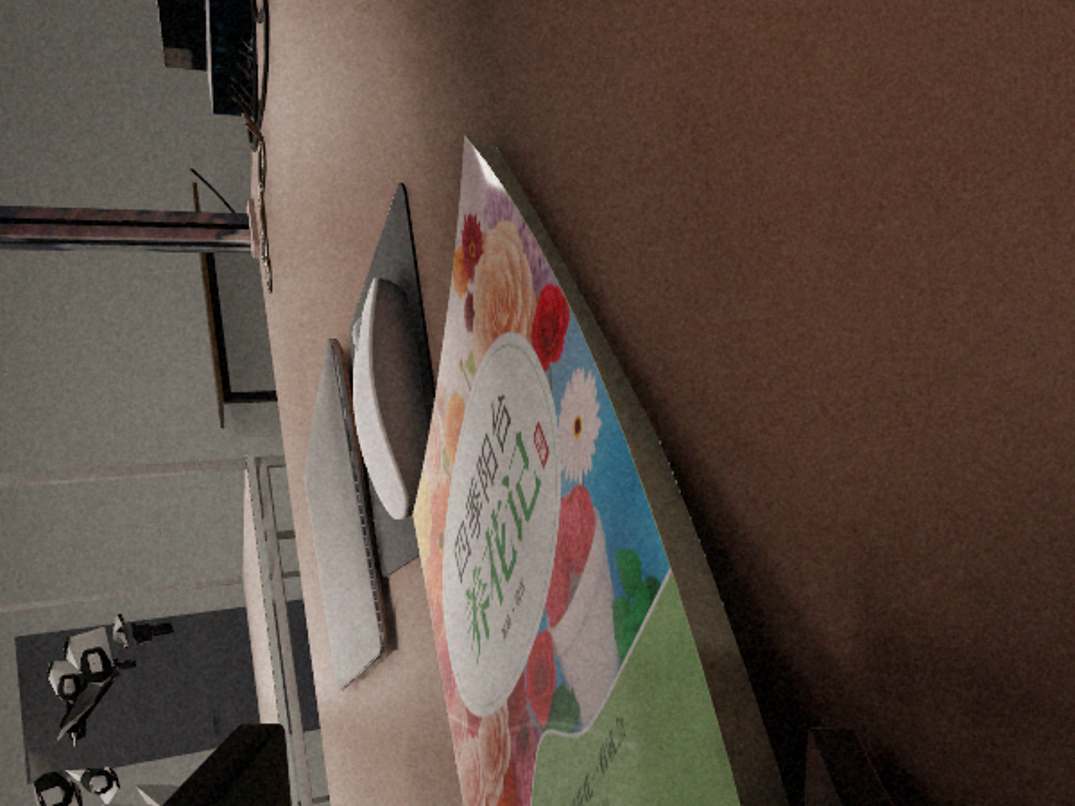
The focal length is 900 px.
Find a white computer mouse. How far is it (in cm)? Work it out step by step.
Pixel: (387, 339)
Endpoints: (371, 283), (405, 517)
Apparent size = sqrt((405 - 371)^2 + (517 - 283)^2) = 236 px
True size ≈ 10.6 cm
Depth = focal length * true size / apparent size = 900 * 10.6 / 236 = 40.4 cm
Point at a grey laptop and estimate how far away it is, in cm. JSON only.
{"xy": [346, 484], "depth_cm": 59.1}
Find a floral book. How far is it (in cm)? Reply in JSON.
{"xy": [615, 724], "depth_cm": 19.6}
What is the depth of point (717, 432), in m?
0.183
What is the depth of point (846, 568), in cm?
15.0
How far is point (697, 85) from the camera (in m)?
0.176
